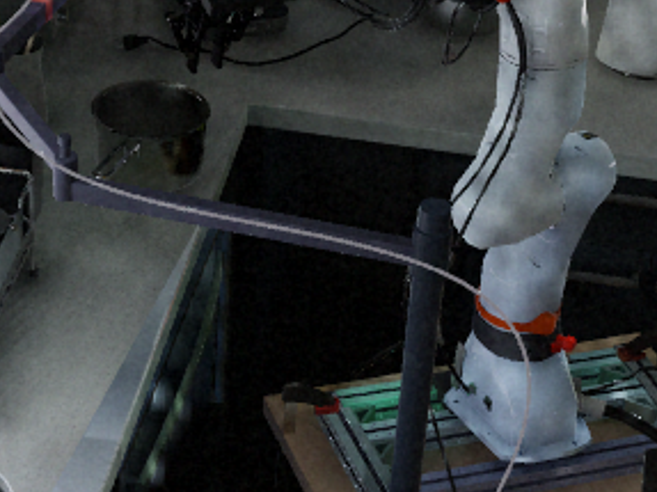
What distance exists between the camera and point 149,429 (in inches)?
103.63

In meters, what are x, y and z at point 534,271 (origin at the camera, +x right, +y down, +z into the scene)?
(0.271, 0.033, 2.613)

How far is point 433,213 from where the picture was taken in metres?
2.069

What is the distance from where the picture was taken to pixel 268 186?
3.268m

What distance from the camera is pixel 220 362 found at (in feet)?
10.349

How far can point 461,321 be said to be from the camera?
11.016 feet

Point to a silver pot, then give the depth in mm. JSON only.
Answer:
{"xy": [140, 122], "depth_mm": 3026}

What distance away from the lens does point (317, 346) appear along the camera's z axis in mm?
3429

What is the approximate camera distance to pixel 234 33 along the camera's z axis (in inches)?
115.42

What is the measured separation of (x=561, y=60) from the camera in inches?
96.29
